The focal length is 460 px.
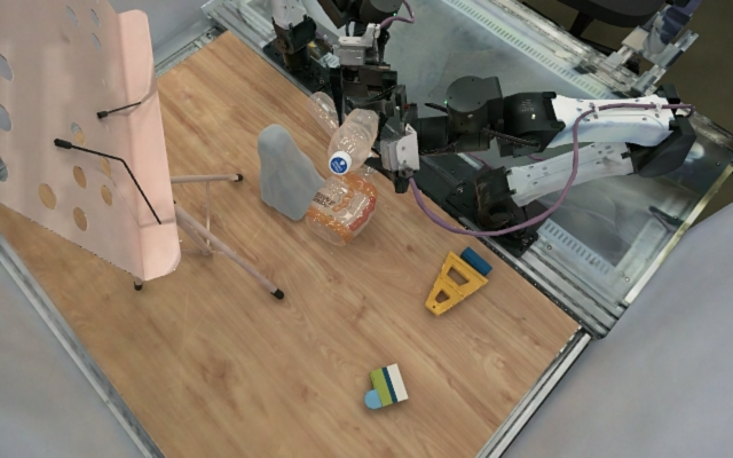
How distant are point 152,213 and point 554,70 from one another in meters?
1.007

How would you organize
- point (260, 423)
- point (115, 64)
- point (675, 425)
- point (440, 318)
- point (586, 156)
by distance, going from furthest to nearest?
point (440, 318) → point (260, 423) → point (586, 156) → point (115, 64) → point (675, 425)

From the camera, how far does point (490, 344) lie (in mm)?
870

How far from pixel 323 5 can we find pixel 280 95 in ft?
1.205

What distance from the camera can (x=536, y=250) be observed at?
0.944 m

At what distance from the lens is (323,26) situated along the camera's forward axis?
3.916ft

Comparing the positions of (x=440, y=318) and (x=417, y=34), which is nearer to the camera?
(x=440, y=318)

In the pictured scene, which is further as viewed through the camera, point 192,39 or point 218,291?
point 192,39

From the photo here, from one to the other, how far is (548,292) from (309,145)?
1.987ft

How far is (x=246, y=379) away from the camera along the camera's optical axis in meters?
0.847

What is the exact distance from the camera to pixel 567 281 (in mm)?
923

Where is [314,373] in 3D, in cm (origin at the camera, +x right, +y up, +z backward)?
(-9.7, -27.1, -85.1)

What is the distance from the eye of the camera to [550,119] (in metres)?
0.632

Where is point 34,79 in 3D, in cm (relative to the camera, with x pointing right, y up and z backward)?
(-28.8, 13.0, -39.5)

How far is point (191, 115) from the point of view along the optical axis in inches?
42.87

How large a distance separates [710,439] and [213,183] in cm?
93.4

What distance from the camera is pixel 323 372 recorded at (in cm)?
85.1
